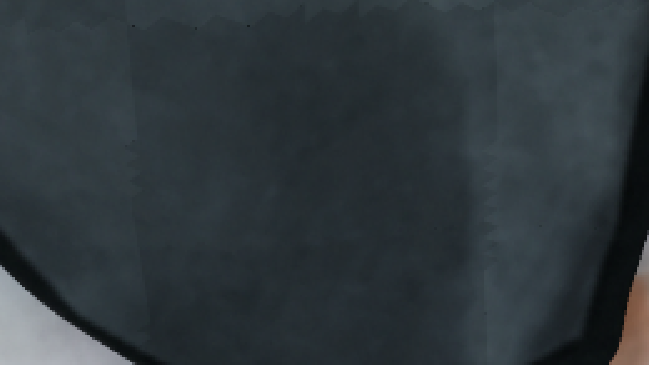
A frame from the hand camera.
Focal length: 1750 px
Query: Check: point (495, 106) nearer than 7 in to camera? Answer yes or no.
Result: no
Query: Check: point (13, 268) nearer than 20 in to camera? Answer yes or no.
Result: yes
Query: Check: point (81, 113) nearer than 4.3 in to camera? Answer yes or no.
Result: no
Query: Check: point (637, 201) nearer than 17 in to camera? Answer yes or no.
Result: yes
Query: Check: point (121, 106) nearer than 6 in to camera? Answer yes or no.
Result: no
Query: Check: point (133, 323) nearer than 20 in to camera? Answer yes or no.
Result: yes
